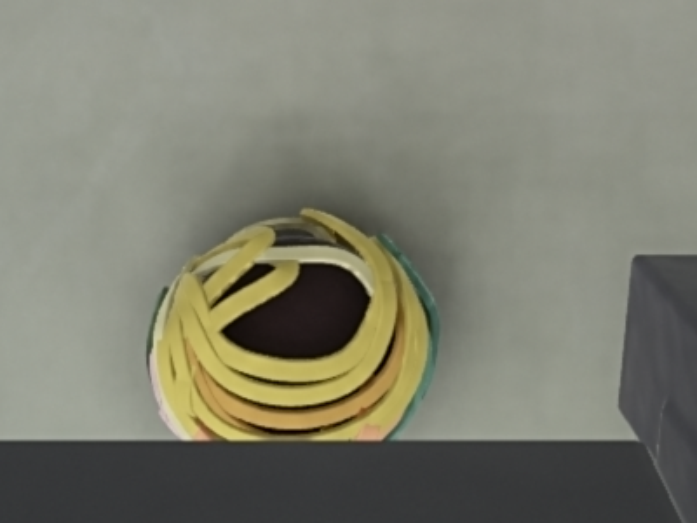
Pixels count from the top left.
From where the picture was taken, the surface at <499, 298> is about 7.1 inches away.
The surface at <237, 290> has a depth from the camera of 6.3 inches.
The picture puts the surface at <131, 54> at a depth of 7.0 inches.
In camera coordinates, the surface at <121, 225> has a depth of 7.2 inches.
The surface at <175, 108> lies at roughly 7.1 inches from the camera.
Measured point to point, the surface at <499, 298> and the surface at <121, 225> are 2.1 inches apart.
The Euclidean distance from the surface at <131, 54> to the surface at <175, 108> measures 0.4 inches.
